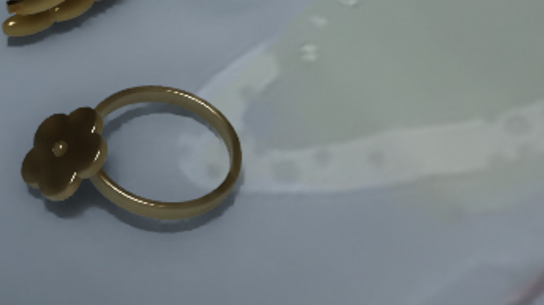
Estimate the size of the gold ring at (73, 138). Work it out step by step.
True span ≈ 2.5 cm
Edge pixels: (36, 130), (241, 167)
Span in the image = √((241 − 36)² + (167 − 130)²) = 208 px
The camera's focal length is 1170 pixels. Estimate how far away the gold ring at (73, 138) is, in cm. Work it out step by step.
Depth = focal length × true span ÷ span in the image = 1170 × 2.5 ÷ 208 = 14.1 cm
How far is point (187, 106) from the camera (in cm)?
14.5
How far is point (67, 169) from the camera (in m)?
0.133
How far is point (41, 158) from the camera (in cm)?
13.7
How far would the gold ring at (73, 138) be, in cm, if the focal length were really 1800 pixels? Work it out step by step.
Depth = focal length × true span ÷ span in the image = 1800 × 2.5 ÷ 208 = 21.6 cm
